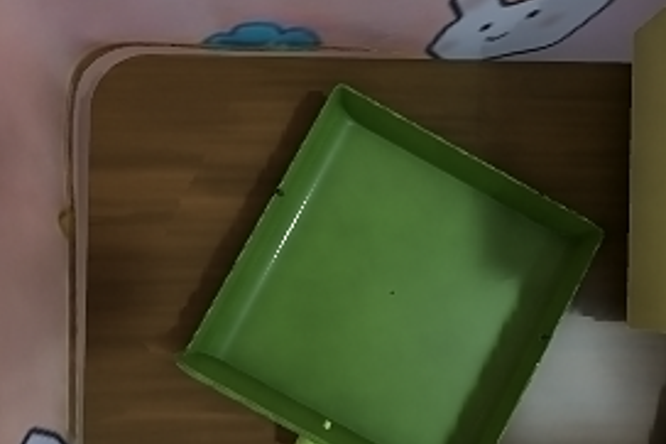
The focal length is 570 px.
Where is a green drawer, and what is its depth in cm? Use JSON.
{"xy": [437, 244], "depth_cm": 39.4}
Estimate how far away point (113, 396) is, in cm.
38.2
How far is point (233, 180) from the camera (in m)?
0.392
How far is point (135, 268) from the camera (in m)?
0.386
